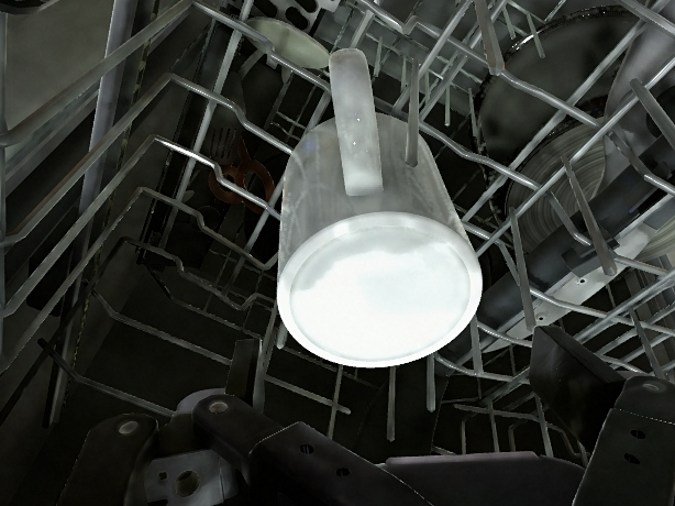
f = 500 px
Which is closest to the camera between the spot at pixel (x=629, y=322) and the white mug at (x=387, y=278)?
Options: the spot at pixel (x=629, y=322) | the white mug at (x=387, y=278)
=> the white mug at (x=387, y=278)
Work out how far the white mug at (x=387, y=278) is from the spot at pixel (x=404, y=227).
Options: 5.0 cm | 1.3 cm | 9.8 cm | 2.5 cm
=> 2.5 cm
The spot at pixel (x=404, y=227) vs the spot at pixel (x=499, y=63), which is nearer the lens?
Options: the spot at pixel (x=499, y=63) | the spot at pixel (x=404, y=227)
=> the spot at pixel (x=499, y=63)
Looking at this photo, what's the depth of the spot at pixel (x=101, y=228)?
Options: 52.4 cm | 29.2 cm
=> 29.2 cm
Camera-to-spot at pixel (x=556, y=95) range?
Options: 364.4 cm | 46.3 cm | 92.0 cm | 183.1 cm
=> 46.3 cm
